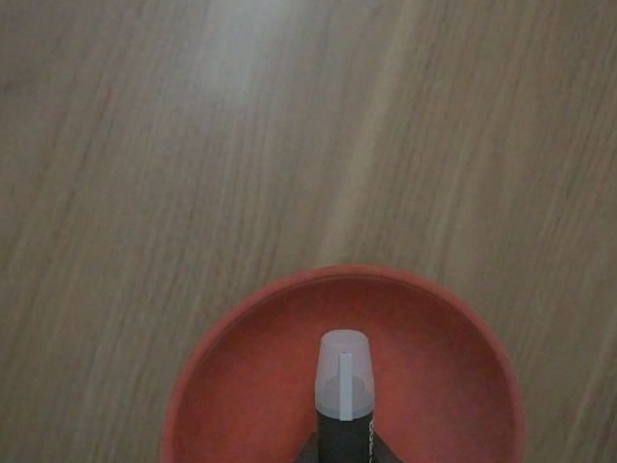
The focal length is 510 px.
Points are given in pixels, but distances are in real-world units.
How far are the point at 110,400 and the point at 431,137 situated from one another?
0.716 ft

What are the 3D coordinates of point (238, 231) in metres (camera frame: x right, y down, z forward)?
(-0.037, 0.000, 0.266)

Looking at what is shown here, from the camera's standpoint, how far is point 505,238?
0.279 meters

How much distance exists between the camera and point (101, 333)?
10.47 inches

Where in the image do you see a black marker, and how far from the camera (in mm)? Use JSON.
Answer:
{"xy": [350, 452], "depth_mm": 165}

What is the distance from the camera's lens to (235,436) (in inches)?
10.38

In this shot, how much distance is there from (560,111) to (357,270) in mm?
154

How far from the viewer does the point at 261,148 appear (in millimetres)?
263

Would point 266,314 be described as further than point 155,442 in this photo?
No

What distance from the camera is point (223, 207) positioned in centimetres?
26.4

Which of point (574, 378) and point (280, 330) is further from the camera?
point (574, 378)

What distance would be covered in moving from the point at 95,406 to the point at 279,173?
154mm

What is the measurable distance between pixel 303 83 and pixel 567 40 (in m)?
0.147

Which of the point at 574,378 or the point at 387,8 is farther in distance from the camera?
the point at 574,378

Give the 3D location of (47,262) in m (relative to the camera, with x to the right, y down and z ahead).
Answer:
(-0.131, 0.016, 0.260)

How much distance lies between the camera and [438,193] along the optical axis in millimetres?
273

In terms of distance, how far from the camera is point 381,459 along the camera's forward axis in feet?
0.521

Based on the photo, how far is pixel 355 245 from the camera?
27.2 cm
